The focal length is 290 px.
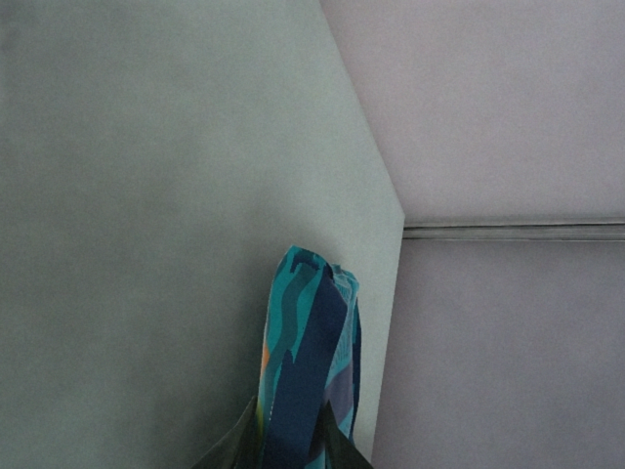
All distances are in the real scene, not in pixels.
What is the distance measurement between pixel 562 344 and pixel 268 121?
468 millimetres

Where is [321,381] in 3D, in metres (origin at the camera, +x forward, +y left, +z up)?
(0.133, -0.004, -0.068)

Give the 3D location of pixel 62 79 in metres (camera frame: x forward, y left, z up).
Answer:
(0.108, 0.094, 0.059)

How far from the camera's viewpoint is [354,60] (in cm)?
32.7

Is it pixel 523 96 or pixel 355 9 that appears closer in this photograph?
pixel 355 9

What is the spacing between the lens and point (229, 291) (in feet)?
0.579

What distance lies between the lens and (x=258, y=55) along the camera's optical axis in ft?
0.658

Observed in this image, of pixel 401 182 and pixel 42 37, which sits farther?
pixel 401 182

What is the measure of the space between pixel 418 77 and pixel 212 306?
1.065ft

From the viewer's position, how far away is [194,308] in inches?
6.12

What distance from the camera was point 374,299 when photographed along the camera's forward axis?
39.7 centimetres

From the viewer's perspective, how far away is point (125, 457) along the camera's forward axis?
125 millimetres

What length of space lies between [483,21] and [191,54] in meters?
0.267

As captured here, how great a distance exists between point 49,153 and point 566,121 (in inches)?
17.80

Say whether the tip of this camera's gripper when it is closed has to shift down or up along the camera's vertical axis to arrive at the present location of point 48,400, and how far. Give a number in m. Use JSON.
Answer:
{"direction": "up", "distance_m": 0.052}

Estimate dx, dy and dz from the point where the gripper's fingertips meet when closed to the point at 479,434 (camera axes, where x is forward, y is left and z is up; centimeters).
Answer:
(20.7, -23.2, -15.2)

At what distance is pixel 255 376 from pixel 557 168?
448 millimetres

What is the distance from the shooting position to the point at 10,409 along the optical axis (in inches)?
3.76

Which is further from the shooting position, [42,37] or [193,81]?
[193,81]

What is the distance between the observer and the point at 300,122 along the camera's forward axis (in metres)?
0.245

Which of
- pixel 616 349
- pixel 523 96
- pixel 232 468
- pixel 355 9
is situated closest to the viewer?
pixel 232 468

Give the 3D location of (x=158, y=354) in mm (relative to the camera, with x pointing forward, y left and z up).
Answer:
(138, 74, -58)

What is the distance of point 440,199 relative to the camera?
497 millimetres

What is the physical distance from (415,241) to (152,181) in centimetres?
50.7

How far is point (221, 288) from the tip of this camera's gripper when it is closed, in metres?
0.090

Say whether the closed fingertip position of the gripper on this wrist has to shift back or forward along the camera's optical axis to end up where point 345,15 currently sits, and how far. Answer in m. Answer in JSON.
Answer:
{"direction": "forward", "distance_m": 0.119}

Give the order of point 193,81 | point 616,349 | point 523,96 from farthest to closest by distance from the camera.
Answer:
point 616,349 > point 523,96 > point 193,81
